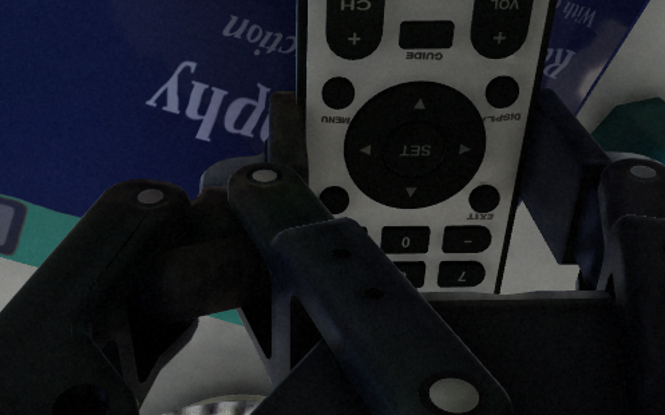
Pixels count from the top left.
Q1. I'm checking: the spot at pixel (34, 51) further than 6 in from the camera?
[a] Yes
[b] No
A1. a

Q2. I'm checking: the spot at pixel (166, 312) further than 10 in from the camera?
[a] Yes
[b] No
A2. b

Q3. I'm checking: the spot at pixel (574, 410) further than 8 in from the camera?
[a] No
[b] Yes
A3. a

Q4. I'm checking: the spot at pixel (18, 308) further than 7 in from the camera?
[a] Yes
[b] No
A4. b

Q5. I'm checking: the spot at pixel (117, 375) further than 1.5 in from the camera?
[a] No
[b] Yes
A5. b

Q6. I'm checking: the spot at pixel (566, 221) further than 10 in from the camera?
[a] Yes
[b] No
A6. b

